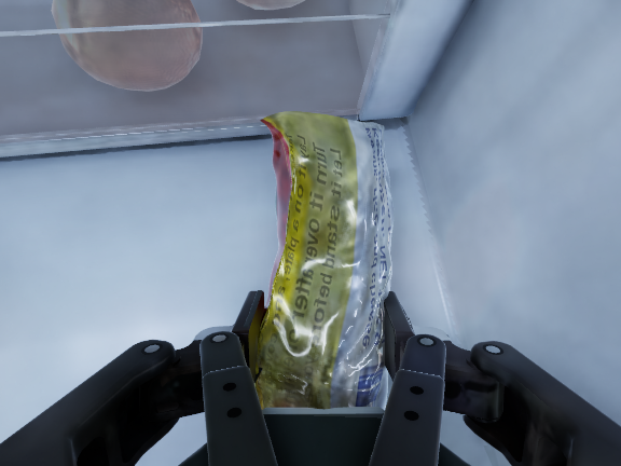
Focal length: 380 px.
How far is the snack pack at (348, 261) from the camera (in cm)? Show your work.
Real size ≈ 5.0 cm
Endpoints: (275, 260), (391, 262)
Size in pixels = √((391 - 275)² + (262 - 260)²) = 116 px
Distance from the camera = focal length × real size / size in pixels = 380 × 5.0 / 116 = 16.4 cm
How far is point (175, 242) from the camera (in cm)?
20.9
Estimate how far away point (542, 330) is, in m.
0.14
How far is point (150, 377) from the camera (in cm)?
10.4
